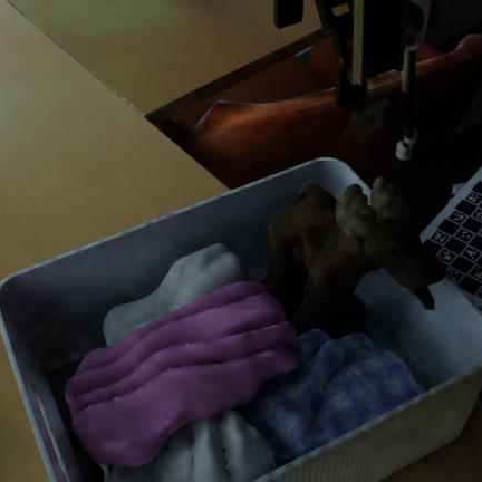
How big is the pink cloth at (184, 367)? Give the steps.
True size: about 20.7 cm
Opposite edges: (75, 433), (283, 308)
Size in the image = sqrt((283 - 75)^2 + (433 - 308)^2) = 243 px
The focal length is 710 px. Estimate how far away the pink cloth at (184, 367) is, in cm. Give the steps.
Distance from the camera = focal length * true size / size in the image = 710 * 20.7 / 243 = 60.5 cm
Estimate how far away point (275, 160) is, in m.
1.12
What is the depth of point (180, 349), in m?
0.62
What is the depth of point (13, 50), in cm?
120.8
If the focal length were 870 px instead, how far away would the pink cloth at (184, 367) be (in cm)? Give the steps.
Distance from the camera = focal length * true size / size in the image = 870 * 20.7 / 243 = 74.1 cm
